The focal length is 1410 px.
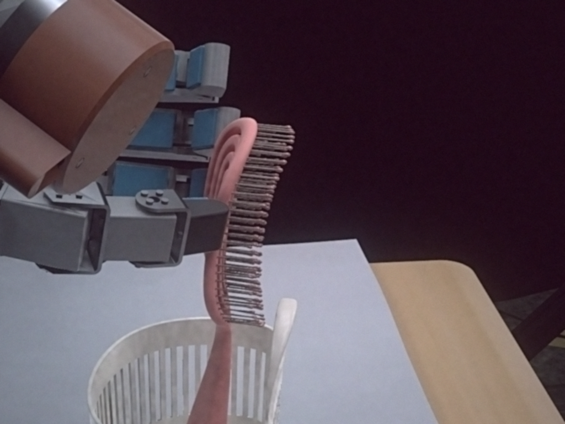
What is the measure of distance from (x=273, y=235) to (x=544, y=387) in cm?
49.8

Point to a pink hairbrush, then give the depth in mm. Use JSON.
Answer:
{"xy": [230, 145], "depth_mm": 778}

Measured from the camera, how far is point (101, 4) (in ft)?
1.637

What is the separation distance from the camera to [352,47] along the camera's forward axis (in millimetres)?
2182

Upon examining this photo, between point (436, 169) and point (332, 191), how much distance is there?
18.0 centimetres

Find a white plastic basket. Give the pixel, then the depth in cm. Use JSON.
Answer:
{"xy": [188, 328], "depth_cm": 91.5}

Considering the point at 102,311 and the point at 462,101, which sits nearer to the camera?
the point at 102,311

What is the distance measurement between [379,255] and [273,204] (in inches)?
8.52

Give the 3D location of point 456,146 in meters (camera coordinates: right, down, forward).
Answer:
(0.284, -0.106, 2.304)

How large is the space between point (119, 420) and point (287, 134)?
4.366ft

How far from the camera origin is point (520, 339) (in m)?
2.164

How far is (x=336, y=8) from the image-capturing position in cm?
213.9

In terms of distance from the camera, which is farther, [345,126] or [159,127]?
[345,126]

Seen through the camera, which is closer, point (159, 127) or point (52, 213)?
point (52, 213)

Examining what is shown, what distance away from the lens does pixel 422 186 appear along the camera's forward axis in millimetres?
2319

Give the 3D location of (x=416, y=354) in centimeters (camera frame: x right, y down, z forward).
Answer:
(10.7, 11.3, 112.9)

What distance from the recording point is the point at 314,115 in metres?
2.195

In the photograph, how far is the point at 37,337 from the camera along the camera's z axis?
3.577 ft

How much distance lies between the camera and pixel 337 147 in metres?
2.240
